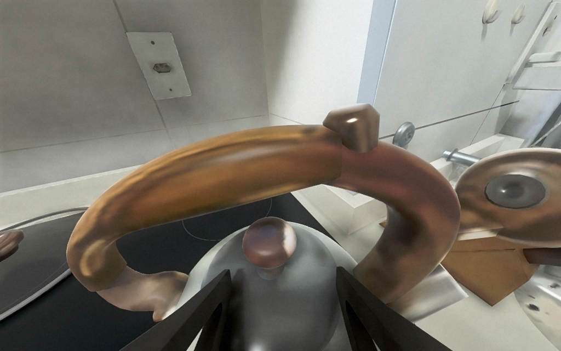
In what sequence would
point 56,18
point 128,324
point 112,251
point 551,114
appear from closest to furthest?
point 112,251 < point 128,324 < point 56,18 < point 551,114

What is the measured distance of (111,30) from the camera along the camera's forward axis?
0.309 m

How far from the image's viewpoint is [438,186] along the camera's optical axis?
0.055m

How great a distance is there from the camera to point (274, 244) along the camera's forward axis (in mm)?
85

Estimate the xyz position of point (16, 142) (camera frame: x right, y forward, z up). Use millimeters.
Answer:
(-505, 317, 62)

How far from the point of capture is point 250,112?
1.593 ft

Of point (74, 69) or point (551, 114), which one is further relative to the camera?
point (551, 114)

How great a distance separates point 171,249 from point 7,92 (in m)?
0.398

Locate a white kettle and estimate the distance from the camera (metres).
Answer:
(419, 192), 0.055 metres

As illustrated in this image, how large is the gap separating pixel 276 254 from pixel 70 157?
1.758 ft

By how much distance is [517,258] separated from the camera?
164 mm

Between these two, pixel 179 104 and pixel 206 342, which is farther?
pixel 179 104

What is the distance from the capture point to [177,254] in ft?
0.860

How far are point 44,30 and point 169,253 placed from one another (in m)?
0.427

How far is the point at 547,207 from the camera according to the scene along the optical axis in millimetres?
61

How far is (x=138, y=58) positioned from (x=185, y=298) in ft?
1.472

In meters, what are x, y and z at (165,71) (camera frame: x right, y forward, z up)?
(-0.253, 0.363, 0.229)

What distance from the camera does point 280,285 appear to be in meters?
0.096
